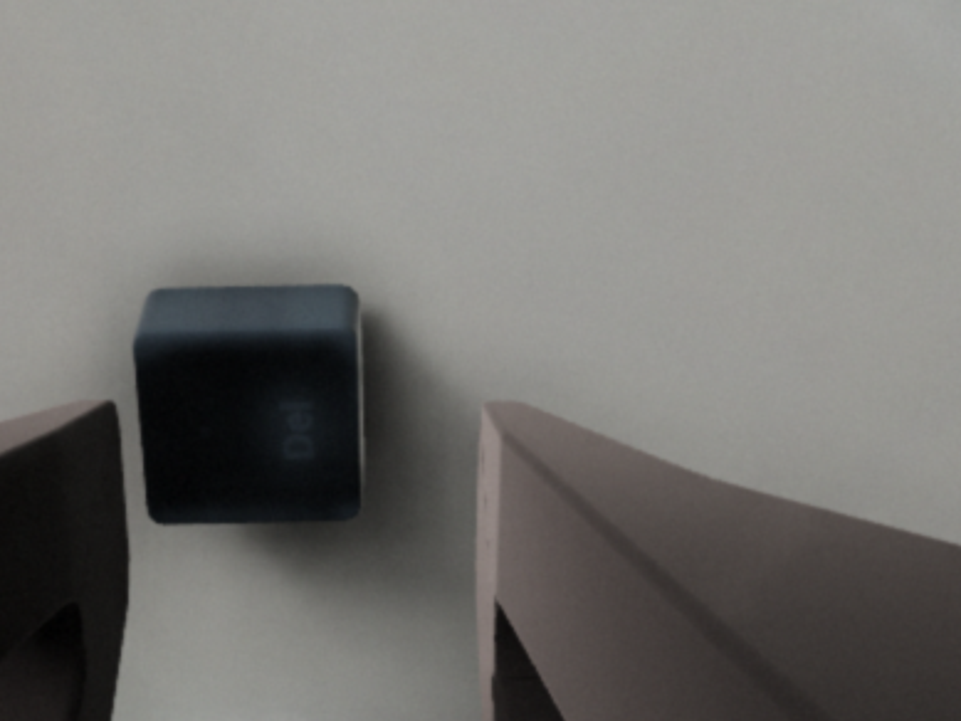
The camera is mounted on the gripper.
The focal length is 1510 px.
hey which is nearer the gripper tips, the spot at pixel [337, 697] or the black keycap?

the black keycap

